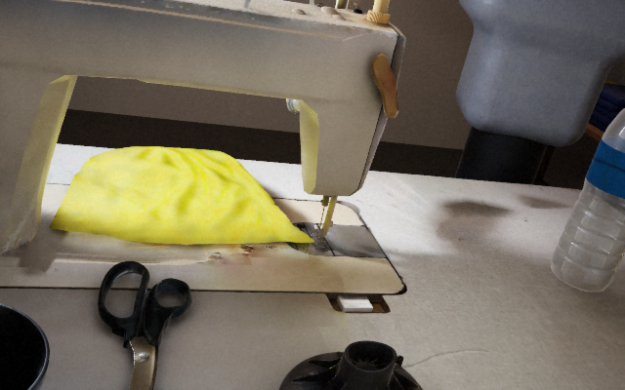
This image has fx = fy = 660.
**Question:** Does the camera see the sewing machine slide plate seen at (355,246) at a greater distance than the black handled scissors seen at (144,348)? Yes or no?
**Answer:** yes

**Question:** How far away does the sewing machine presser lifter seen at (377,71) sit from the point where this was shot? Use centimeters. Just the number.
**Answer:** 55.5

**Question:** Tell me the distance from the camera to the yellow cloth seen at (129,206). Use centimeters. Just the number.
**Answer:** 65.5

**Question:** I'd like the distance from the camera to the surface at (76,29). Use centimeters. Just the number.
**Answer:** 47.7

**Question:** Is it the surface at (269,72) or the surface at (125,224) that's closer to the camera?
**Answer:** surface at (269,72)

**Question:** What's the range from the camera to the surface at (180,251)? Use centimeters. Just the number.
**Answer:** 60.6

